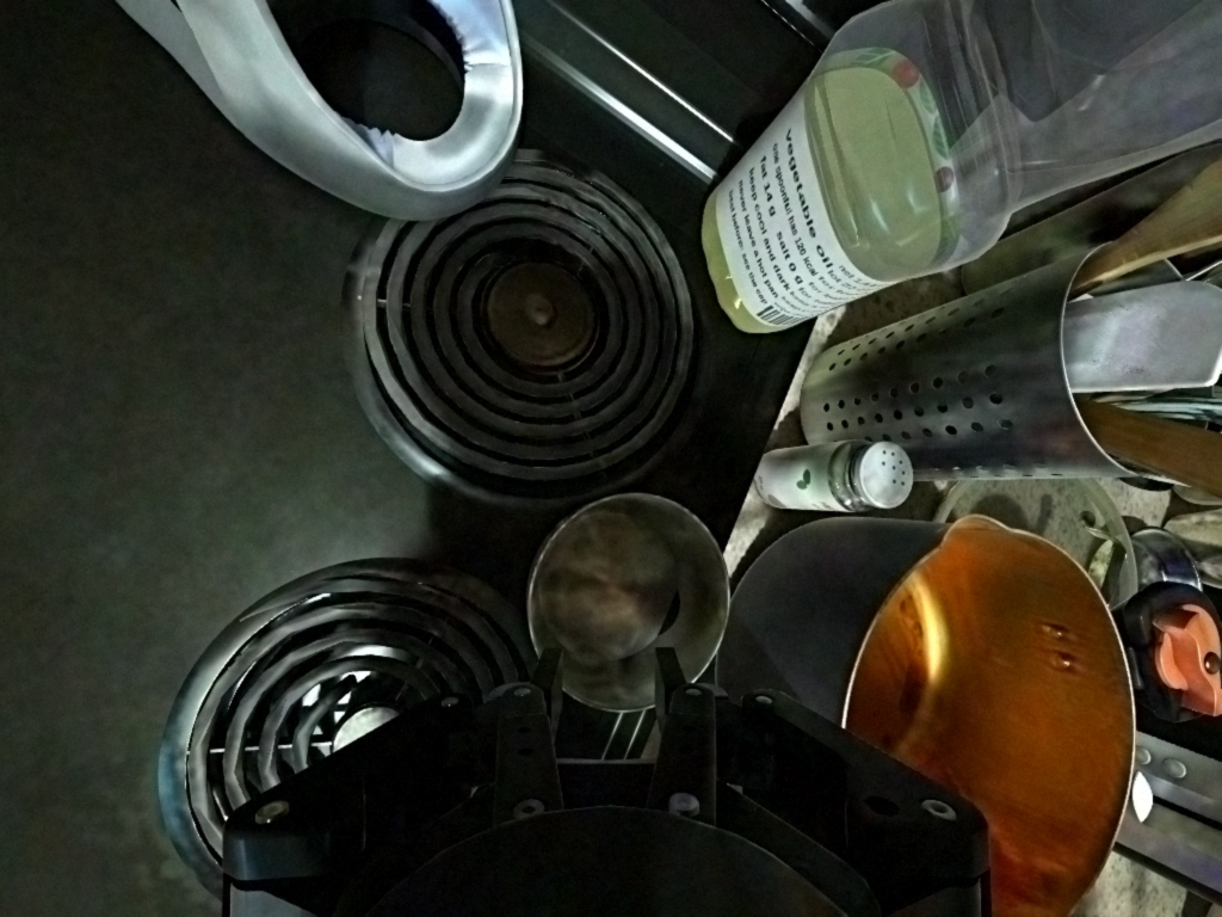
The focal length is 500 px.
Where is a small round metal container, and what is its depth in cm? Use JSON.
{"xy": [604, 597], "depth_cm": 29.1}
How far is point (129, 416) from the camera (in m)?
0.230
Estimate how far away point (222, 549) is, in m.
0.238
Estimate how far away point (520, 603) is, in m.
0.279
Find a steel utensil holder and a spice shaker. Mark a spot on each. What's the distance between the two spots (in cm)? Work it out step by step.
Steel utensil holder: at (1055, 445), depth ~ 24.6 cm
Spice shaker: at (803, 469), depth ~ 32.8 cm
Offset in the image plane ~ 9.4 cm
Depth offset = 32.8 - 24.6 = 8.2 cm
Total distance = sqrt(offset in the image plane**2 + depth offset**2) = sqrt(9.4**2 + 8.2**2) = 12.5 cm
